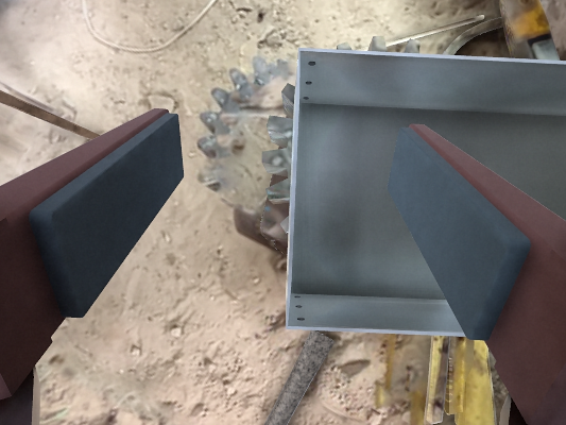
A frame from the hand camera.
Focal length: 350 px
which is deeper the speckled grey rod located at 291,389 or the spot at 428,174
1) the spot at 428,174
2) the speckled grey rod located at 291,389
2
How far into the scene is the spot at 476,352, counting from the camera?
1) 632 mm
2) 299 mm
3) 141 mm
2
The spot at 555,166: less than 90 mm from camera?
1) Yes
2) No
2
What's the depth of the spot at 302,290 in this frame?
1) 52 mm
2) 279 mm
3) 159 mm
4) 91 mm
3
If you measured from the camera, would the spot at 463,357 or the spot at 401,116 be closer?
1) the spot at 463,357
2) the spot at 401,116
2
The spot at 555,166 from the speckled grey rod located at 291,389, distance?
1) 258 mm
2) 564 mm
1
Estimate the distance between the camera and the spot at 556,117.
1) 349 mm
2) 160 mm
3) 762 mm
2
